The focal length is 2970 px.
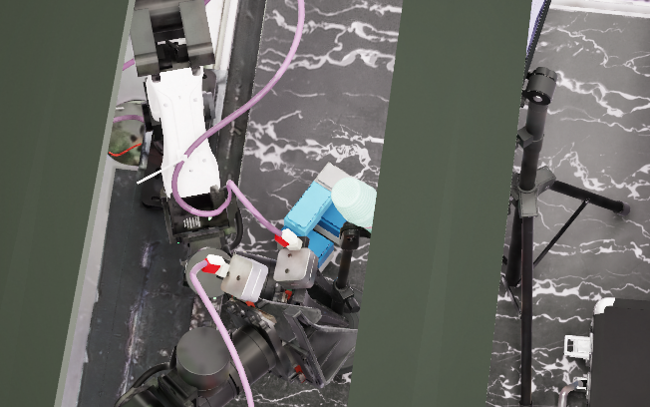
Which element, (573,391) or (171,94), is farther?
(573,391)

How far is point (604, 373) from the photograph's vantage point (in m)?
3.54

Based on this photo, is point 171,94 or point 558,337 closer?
point 171,94

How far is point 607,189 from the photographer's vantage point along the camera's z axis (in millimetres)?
3713

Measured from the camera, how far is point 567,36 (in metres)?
3.81

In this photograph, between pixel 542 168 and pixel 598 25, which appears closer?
pixel 542 168

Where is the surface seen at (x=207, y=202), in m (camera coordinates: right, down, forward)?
(-0.137, -0.002, 3.459)

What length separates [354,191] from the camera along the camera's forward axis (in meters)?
3.24

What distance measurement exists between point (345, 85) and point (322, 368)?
62.8 cm

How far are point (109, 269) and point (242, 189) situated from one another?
0.649ft

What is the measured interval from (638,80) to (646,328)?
378 mm

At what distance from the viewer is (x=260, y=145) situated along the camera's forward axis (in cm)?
374.4

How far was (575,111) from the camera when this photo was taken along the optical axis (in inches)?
148.09

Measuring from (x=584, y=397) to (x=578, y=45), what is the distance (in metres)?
0.49

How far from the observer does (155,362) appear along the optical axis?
361.6 centimetres

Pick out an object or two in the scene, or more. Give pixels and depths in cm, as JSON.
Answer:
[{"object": "black music stand", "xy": [526, 135], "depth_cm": 326.1}]

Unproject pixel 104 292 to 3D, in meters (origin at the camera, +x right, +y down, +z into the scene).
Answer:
(-0.272, 0.110, 3.656)

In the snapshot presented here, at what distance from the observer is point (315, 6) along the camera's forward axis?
12.568 feet
